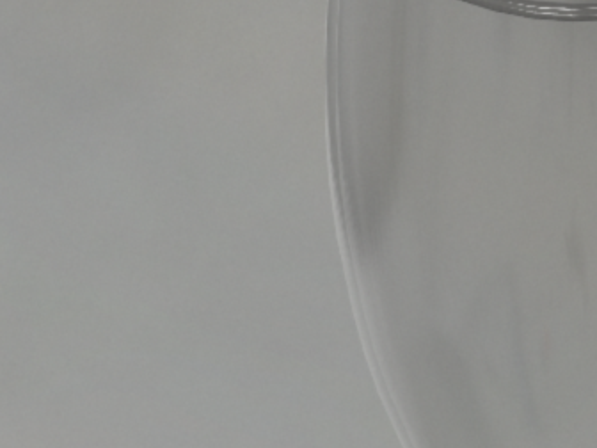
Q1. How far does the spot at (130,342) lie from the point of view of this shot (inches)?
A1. From the lens, the spot at (130,342) is about 27.1 in away.

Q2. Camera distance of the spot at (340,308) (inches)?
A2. In this image, the depth of the spot at (340,308) is roughly 27.2 in.

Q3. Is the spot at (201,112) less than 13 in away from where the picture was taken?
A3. nope

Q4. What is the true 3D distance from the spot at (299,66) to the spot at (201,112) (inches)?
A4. The straight-line distance between the spot at (299,66) and the spot at (201,112) is 0.8 in.

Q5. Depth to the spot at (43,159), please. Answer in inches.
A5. The spot at (43,159) is at a depth of 28.3 in.

